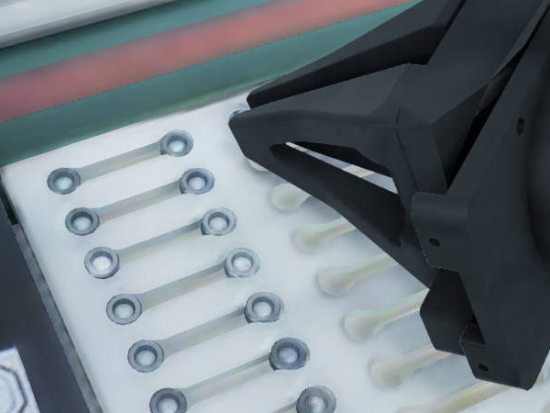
Which has more distance from the camera: pixel 214,11 or pixel 97,409?
1. pixel 97,409 2. pixel 214,11
=> 2. pixel 214,11
Is the gap between the camera and pixel 192,10 smaller than 60 cm?
1. Yes 2. No
=> 1. Yes
How far away does pixel 173,117 sit from the point where this was shot?
1. 115.2 cm 2. 63.5 cm 3. 35.0 cm 4. 19.3 cm
=> 3. 35.0 cm
How far is pixel 178,150 from where the picture was taken?
1. 16.3 cm 2. 34.5 cm
=> 2. 34.5 cm
Report the depth value at pixel 388,184.
1. 72.0 cm 2. 34.3 cm
=> 2. 34.3 cm
Calculate the distance from pixel 173,117 to pixel 97,409.
1. 2.2 cm 2. 9.6 cm 3. 4.6 cm
=> 2. 9.6 cm
